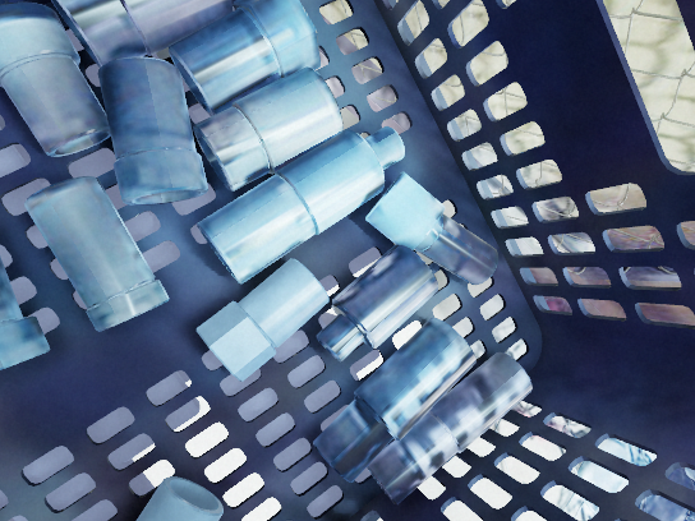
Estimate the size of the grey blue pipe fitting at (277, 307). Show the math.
Physical span: about 5.5 cm
Edge pixels: (217, 356), (315, 278)
Span in pixels = sqrt((315 - 217)^2 + (356 - 278)^2) = 125 px
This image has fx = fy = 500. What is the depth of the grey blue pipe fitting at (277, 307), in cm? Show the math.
Depth = focal length * physical span / span in pixels = 500 * 5.5 / 125 = 22.0 cm
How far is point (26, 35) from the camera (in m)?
0.182
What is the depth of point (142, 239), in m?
0.227
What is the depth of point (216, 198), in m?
0.238
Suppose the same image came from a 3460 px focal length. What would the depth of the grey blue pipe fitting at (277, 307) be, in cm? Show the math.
Depth = focal length * physical span / span in pixels = 3460 * 5.5 / 125 = 152.2 cm
